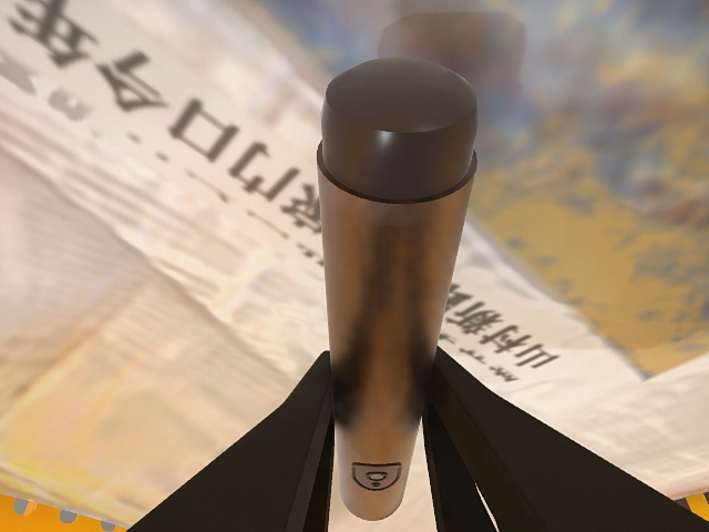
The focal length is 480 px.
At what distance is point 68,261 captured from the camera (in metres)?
0.11

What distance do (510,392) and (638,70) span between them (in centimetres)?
10.7

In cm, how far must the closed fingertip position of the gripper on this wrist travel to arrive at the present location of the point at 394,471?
3.0

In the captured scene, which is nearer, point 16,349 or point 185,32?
point 185,32

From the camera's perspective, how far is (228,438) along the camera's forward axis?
0.15 m

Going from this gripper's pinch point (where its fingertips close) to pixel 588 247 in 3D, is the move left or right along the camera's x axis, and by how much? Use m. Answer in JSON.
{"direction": "right", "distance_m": 0.047}

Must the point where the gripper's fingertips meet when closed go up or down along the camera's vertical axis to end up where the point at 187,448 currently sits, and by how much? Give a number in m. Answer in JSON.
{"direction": "down", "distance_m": 0.031}

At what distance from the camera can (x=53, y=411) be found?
129 mm

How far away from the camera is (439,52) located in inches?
2.99

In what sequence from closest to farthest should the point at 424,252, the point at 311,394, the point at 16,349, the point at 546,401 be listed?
the point at 424,252
the point at 311,394
the point at 16,349
the point at 546,401

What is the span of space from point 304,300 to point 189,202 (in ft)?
0.13

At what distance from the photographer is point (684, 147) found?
0.09 metres

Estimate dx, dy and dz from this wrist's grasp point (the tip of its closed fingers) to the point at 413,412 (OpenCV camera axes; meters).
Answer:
(0.007, 0.007, -0.017)

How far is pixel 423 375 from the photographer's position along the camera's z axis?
0.314 ft

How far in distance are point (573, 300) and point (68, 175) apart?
11.8 centimetres

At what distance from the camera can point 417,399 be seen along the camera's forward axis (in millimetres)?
102

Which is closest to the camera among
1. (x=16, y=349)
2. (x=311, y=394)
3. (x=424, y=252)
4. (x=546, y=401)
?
(x=424, y=252)

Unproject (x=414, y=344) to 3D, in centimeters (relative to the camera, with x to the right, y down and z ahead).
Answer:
(1.1, 1.4, 8.4)

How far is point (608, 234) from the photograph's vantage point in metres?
0.10

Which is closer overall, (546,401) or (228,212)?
(228,212)

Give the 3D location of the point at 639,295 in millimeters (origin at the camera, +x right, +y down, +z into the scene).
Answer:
(72, 7, 120)

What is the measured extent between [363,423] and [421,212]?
0.06 m

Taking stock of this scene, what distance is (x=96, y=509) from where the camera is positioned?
0.463 ft

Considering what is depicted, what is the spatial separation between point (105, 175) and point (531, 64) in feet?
0.26

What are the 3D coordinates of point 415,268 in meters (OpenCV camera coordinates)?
(0.009, 0.000, 0.069)

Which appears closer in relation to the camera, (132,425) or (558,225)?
(558,225)

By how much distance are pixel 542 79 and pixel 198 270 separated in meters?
0.08
